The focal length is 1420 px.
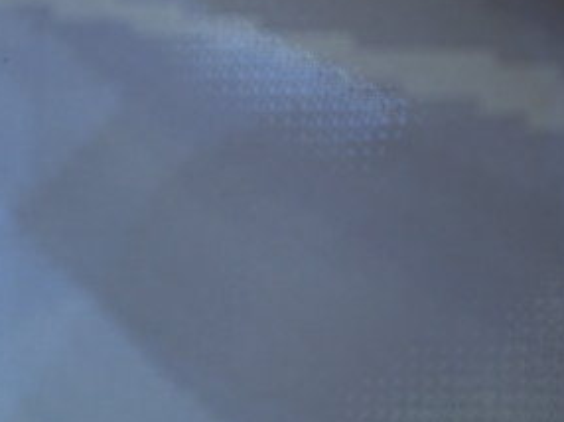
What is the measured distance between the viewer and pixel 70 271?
25.9 cm

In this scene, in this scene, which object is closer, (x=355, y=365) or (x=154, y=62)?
(x=355, y=365)

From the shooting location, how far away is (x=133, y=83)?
11.26 inches

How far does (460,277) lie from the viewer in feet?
0.94

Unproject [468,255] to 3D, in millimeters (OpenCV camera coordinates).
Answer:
(37, 9, 291)

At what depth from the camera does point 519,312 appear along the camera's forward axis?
28.7 centimetres

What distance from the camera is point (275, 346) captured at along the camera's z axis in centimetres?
26.6

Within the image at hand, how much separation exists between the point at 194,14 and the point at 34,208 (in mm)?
62

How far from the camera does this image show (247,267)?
272mm

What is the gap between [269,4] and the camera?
30.9 centimetres

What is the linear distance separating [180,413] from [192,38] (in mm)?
85

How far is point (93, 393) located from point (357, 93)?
3.66 inches

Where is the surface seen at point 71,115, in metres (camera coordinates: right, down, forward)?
(-0.041, -0.019, 0.277)

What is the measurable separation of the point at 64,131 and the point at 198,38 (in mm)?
40

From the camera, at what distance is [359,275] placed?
0.28m

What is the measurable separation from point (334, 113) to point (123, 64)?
46 mm

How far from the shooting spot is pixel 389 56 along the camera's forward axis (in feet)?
1.02

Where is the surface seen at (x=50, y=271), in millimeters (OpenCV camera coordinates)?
(-42, 11, 258)

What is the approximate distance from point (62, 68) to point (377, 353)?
8.4 centimetres
